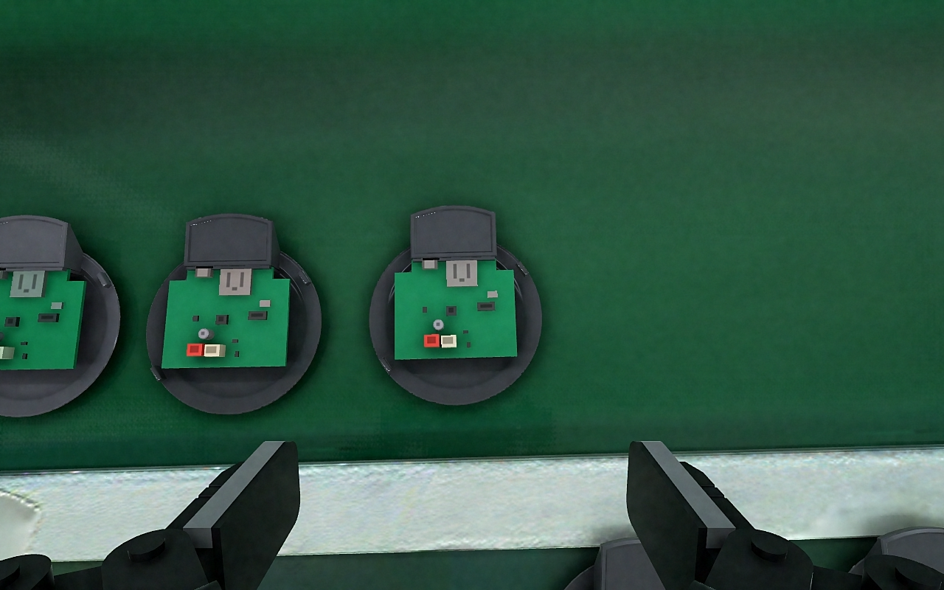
The green circuit board module near (228,296) has a width of 9 centimeters.
The green circuit board module near (228,296) lies at roughly 24 centimeters from the camera.
